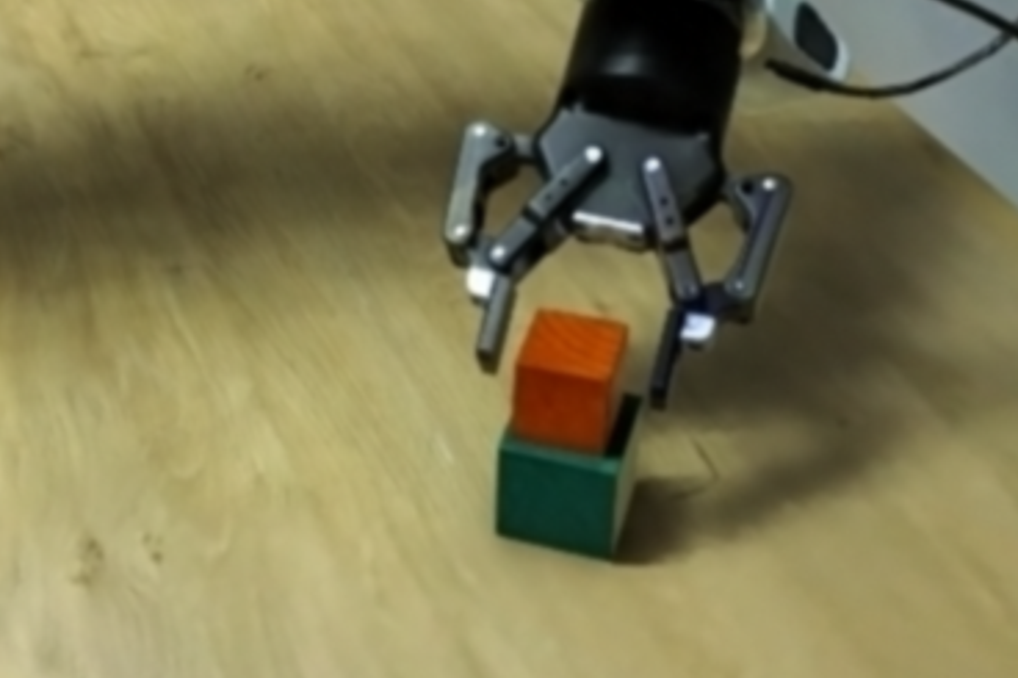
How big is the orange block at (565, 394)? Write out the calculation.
Real span ≈ 5.4 cm
Opposite edges: (555, 448), (581, 315)
Apparent span = sqrt((581 - 555)^2 + (448 - 315)^2) = 136 px
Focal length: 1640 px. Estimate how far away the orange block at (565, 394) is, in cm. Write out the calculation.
Distance = focal length * real span / apparent span = 1640 * 5.4 / 136 = 65.1 cm
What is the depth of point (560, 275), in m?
0.85
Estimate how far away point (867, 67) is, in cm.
164.0
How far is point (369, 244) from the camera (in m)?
0.86
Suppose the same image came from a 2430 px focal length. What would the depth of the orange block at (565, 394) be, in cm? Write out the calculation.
Distance = focal length * real span / apparent span = 2430 * 5.4 / 136 = 96.5 cm
